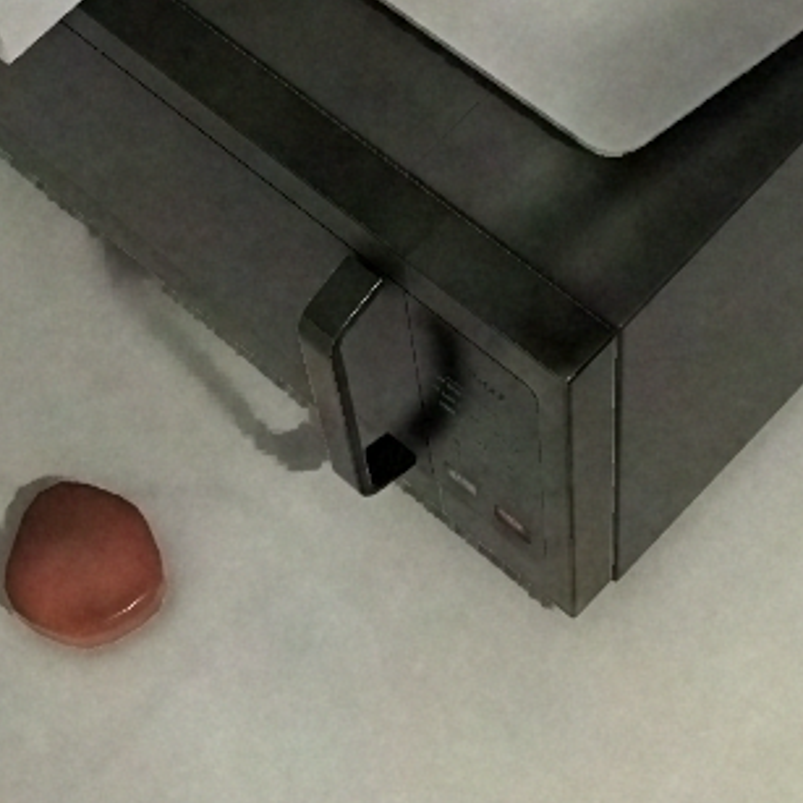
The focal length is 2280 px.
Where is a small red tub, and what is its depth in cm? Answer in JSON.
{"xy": [71, 537], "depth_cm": 131.8}
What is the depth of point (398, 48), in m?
1.096
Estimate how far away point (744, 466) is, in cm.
132.1
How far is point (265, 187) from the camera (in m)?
1.114
